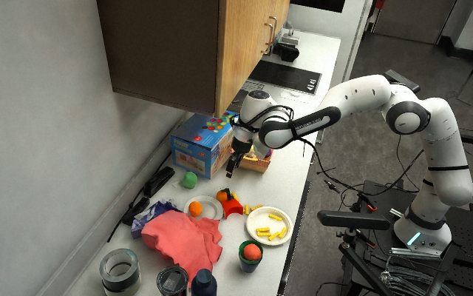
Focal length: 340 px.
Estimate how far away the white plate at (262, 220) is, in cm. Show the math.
Real size ≈ 17.8 cm
Edge pixels: (246, 225), (292, 225)
Apparent size = 292 − 246 = 46 px
Depth = focal length × real size / apparent size = 340 × 17.8 / 46 = 131.6 cm
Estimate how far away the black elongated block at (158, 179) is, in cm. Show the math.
Real size ≈ 16.1 cm
Edge pixels: (143, 195), (170, 168)
Apparent size = √((170 − 143)² + (195 − 168)²) = 38 px
Depth = focal length × real size / apparent size = 340 × 16.1 / 38 = 144.1 cm
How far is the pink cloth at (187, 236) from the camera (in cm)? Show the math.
Real size ≈ 25.6 cm
Edge pixels: (163, 212), (214, 264)
Apparent size = √((214 − 163)² + (264 − 212)²) = 73 px
Depth = focal length × real size / apparent size = 340 × 25.6 / 73 = 119.2 cm
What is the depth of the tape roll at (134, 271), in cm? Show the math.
Real size ≈ 12.2 cm
Edge pixels: (113, 250), (126, 288)
Apparent size = √((126 − 113)² + (288 − 250)²) = 40 px
Depth = focal length × real size / apparent size = 340 × 12.2 / 40 = 103.7 cm
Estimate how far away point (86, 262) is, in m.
1.14
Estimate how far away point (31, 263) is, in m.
0.90
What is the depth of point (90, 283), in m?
1.09
